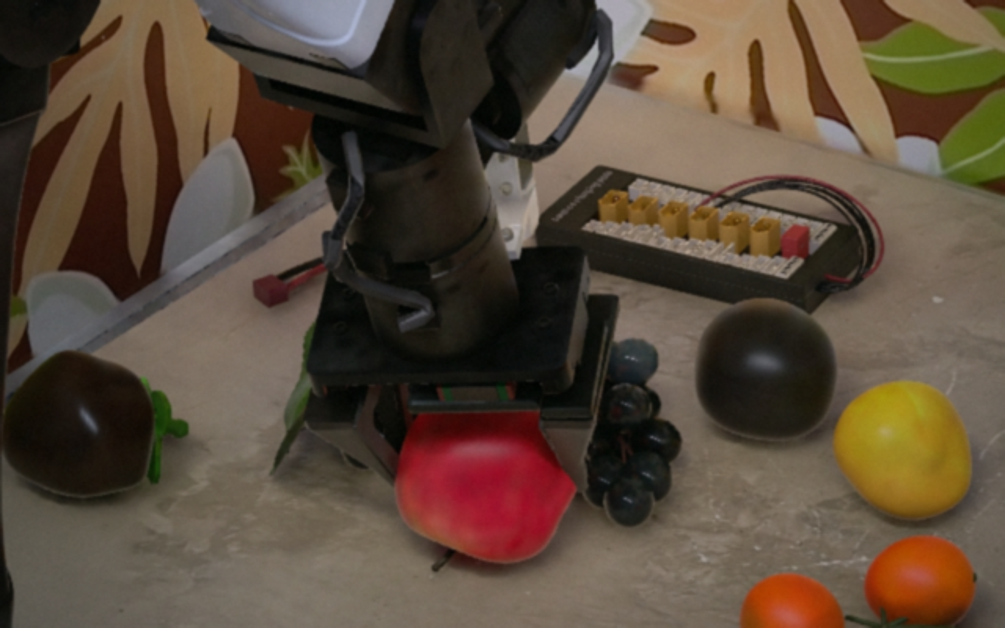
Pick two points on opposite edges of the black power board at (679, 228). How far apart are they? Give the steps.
True size ≈ 15.7 cm
Endpoints: (546, 210), (882, 256)
Size in the image = sqrt((882 - 546)^2 + (256 - 210)^2) = 339 px
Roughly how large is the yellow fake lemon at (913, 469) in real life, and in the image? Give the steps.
True size ≈ 5.7 cm
Endpoints: (872, 387), (936, 514)
Size in the image = sqrt((936 - 872)^2 + (514 - 387)^2) = 142 px
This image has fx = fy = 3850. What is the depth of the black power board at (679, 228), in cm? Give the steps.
Distance = focal length * true size / size in the image = 3850 * 15.7 / 339 = 178.3 cm
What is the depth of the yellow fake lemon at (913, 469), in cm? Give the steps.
Distance = focal length * true size / size in the image = 3850 * 5.7 / 142 = 154.5 cm
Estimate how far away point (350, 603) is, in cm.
151.6
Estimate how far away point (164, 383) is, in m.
1.667
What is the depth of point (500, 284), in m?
1.444
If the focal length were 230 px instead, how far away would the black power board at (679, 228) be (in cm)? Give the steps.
Distance = focal length * true size / size in the image = 230 * 15.7 / 339 = 10.7 cm
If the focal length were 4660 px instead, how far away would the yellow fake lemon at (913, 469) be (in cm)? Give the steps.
Distance = focal length * true size / size in the image = 4660 * 5.7 / 142 = 187.1 cm
